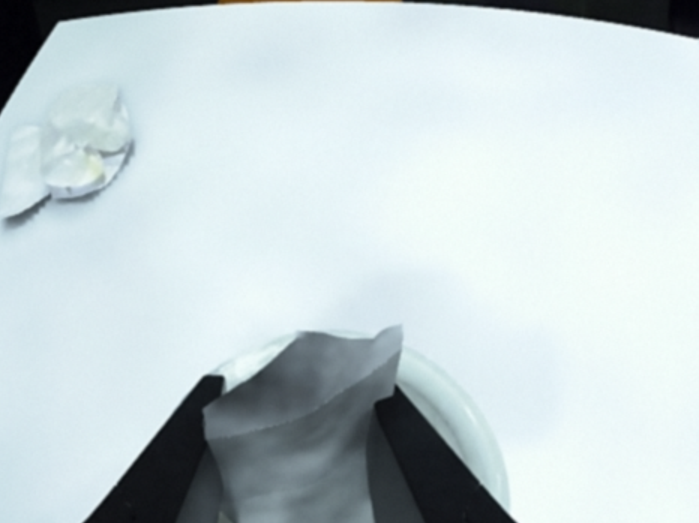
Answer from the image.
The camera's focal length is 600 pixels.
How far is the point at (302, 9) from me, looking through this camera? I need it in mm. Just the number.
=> 603
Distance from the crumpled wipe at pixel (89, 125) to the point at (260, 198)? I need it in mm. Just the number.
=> 190
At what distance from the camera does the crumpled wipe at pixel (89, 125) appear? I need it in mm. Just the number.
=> 510
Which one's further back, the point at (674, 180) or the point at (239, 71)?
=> point at (239, 71)
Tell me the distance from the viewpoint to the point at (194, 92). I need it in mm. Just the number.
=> 547
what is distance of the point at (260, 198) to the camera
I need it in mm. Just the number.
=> 472
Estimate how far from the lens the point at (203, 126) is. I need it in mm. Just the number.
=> 521
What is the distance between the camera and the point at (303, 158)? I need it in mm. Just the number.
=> 491
